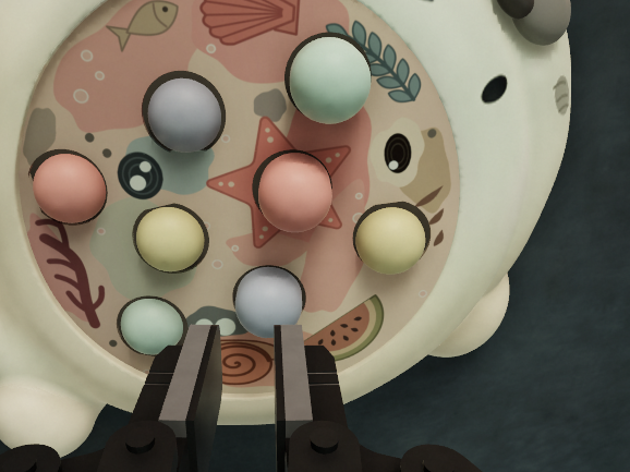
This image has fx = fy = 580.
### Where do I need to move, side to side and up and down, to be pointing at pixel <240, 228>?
0.5cm to the left; 1.4cm up

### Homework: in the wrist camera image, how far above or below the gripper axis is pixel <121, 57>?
6.7cm up

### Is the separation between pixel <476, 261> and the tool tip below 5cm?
No

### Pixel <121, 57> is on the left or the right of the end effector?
Left

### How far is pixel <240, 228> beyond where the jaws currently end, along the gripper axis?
Roughly 5.9cm

